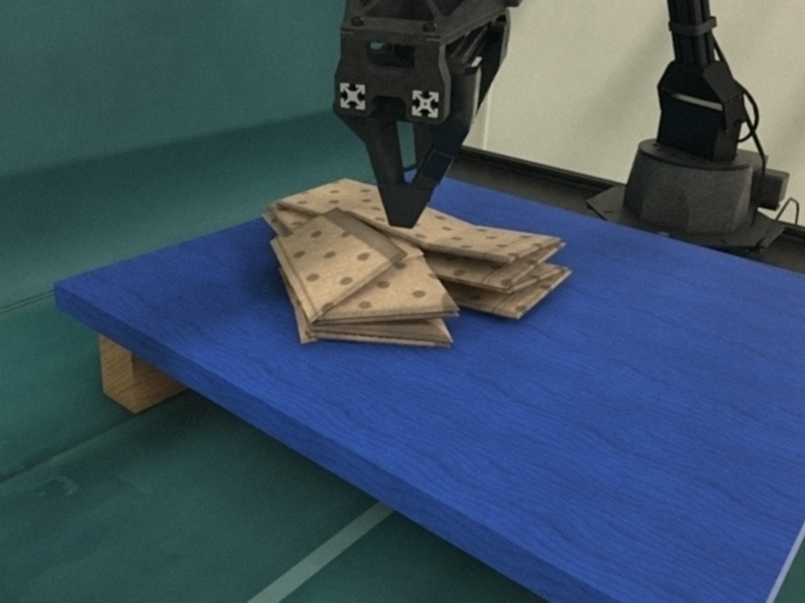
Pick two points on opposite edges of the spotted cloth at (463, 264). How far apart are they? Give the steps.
True size ≈ 20.7 cm
Edge pixels: (279, 259), (568, 268)
Apparent size = √((568 − 279)² + (268 − 259)²) = 289 px
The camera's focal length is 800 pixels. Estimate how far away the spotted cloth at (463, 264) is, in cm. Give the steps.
Distance = focal length × true size ÷ apparent size = 800 × 20.7 ÷ 289 = 57.3 cm
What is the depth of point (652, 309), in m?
0.57
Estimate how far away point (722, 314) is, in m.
0.57
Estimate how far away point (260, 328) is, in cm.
51.5
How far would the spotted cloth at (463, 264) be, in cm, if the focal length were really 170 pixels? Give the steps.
Distance = focal length × true size ÷ apparent size = 170 × 20.7 ÷ 289 = 12.2 cm
